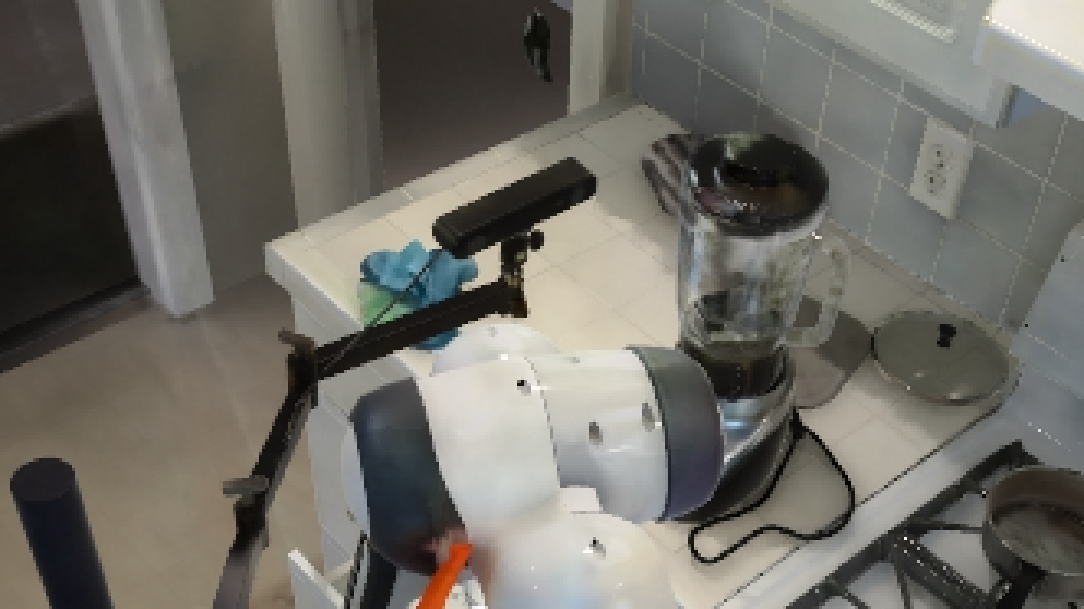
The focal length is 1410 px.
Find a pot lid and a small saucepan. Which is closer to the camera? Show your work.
Pot lid: pixel (980, 368), depth ~ 170.3 cm
Small saucepan: pixel (1052, 532), depth ~ 153.6 cm
Depths: 153.6 < 170.3
Answer: small saucepan
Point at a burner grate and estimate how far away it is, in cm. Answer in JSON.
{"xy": [869, 554], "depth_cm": 151.5}
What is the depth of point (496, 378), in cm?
77.7
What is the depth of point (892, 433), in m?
1.64
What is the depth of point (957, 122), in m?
1.70
